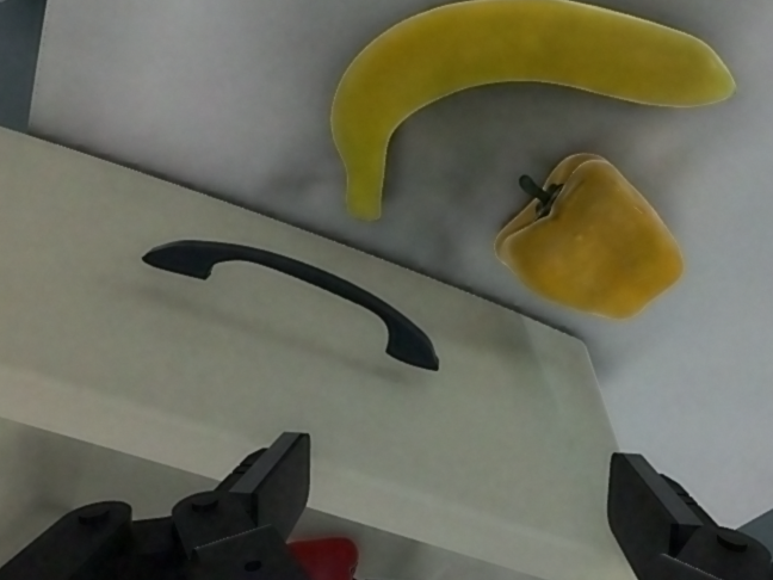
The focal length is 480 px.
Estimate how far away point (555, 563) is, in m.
0.191
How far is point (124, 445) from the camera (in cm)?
17.0
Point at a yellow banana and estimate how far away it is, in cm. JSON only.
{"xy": [593, 38], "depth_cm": 19.9}
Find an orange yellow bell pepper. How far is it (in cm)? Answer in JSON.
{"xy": [582, 245], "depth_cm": 22.1}
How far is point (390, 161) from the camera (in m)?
0.271
